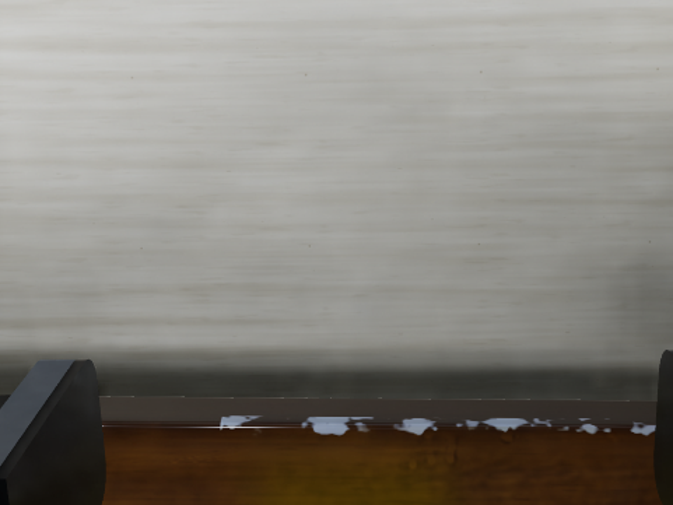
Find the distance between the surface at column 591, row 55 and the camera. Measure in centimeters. 29.3 centimetres.
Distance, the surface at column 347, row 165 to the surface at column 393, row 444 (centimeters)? 9.9 centimetres.
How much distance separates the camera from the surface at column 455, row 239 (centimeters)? 30.4 centimetres.
